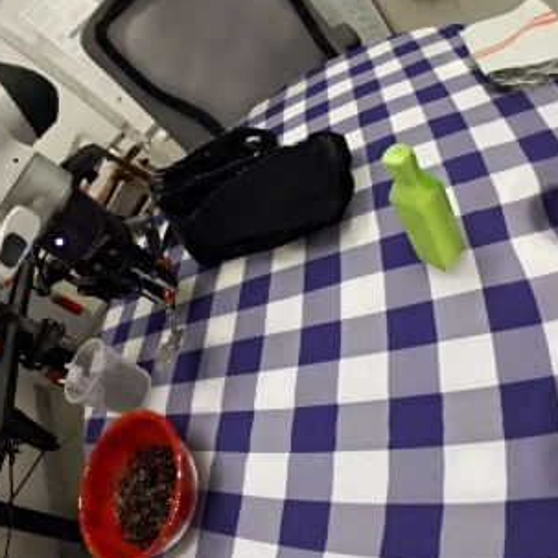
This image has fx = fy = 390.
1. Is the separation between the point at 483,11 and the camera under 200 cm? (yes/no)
Yes.
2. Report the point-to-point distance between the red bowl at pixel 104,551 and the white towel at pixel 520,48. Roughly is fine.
72 cm.
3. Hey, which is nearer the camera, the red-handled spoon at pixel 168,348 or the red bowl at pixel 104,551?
The red bowl.
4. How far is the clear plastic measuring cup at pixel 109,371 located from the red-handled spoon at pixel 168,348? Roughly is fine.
7 cm.
